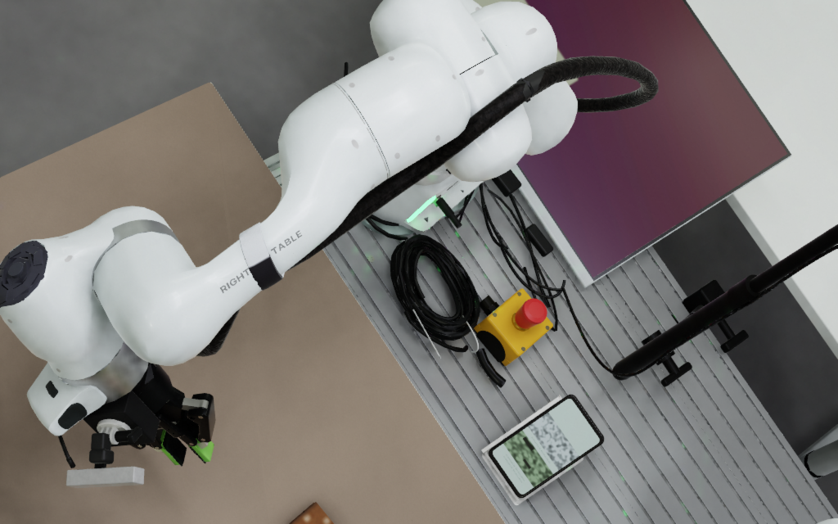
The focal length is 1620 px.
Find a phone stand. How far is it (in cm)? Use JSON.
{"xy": [511, 492], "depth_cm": 223.1}
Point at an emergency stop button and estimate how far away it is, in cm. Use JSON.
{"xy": [498, 328], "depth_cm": 226.4}
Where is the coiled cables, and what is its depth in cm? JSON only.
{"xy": [458, 310], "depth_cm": 227.3}
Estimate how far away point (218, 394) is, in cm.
197.4
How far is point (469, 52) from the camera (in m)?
1.682
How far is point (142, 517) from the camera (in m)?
1.877
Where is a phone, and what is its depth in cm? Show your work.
Location: (559, 444)
Edge pixels: (502, 476), (589, 416)
Span in pixels = √((589 - 502)² + (476 - 416)²) = 106 px
Real span ≈ 14.6 cm
Depth = focal length × real span / span in pixels = 1620 × 14.6 / 106 = 223.1 cm
